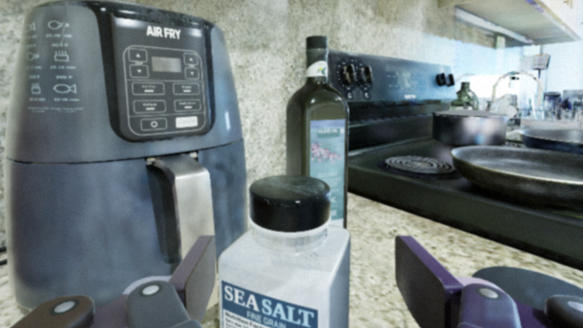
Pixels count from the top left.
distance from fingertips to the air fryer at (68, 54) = 260 mm
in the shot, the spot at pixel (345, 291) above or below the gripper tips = Below
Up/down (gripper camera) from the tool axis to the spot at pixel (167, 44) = Up
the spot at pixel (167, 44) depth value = 285 mm
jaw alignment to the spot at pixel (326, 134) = Right 49 mm, then up 36 mm
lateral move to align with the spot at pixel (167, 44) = Left 125 mm
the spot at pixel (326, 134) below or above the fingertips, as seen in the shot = Above
